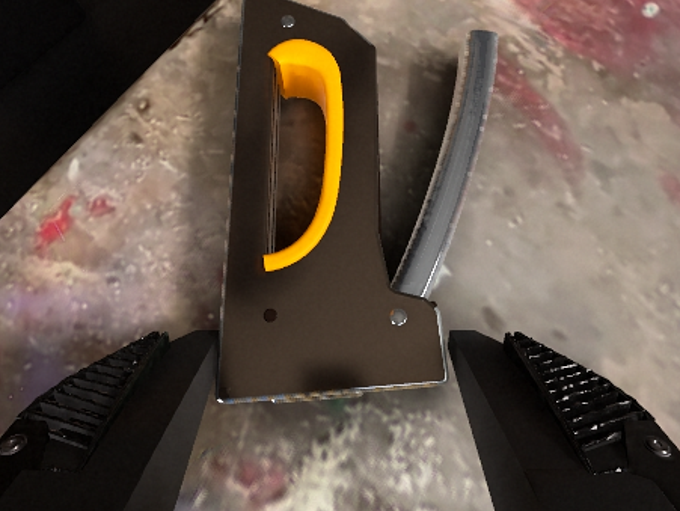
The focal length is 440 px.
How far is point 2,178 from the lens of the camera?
0.438 metres

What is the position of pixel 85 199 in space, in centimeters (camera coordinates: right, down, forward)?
(-10.8, -2.4, 18.6)

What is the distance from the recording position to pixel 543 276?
18.0 cm

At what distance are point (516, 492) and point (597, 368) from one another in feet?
0.309

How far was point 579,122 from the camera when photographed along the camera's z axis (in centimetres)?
19.8

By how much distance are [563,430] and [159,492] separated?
9.8 cm

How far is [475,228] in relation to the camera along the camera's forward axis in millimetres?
185

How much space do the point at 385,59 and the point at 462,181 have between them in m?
0.078

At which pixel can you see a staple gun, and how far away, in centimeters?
(320, 288), 15.4 centimeters

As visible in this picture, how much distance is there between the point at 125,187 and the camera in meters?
0.188

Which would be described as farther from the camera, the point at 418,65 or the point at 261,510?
the point at 418,65

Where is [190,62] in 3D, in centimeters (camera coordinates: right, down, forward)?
(-7.0, -9.0, 20.4)

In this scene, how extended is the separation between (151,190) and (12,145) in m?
0.373

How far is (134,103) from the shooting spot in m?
0.198

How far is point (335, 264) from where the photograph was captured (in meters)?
0.157

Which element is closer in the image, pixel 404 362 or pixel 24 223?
pixel 404 362

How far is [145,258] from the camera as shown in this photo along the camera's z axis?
0.180 metres

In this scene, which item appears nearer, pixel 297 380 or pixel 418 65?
pixel 297 380
